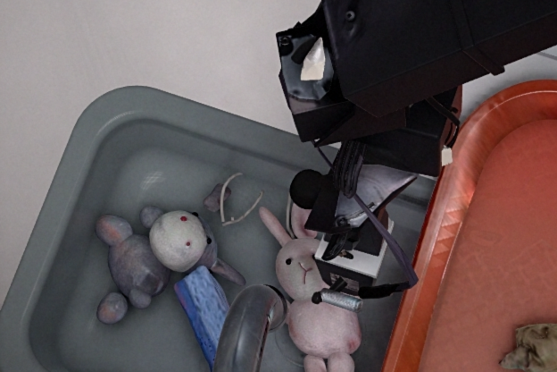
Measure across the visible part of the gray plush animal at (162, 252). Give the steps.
Physical span ≈ 6.5 cm
Edge pixels: (108, 265), (215, 240)
Span in the image = sqrt((215 - 108)^2 + (265 - 240)^2) = 110 px
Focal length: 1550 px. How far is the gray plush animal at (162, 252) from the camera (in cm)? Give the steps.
Distance from the camera = focal length * physical span / span in the image = 1550 * 6.5 / 110 = 91.6 cm
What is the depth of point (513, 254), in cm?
82.3
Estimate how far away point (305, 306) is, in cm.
86.4
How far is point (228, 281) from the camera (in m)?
0.893
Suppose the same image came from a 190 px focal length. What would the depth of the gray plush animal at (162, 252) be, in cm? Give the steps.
Distance from the camera = focal length * physical span / span in the image = 190 * 6.5 / 110 = 11.2 cm
